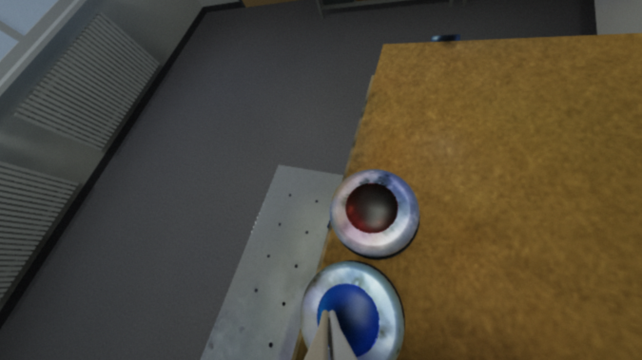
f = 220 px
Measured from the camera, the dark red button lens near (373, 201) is 0.163 m away.
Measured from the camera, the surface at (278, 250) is 0.657 m away.
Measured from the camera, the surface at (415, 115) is 0.222 m away.
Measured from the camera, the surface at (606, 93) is 0.177 m away.
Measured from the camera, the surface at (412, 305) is 0.166 m away.
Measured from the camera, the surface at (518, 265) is 0.155 m away.
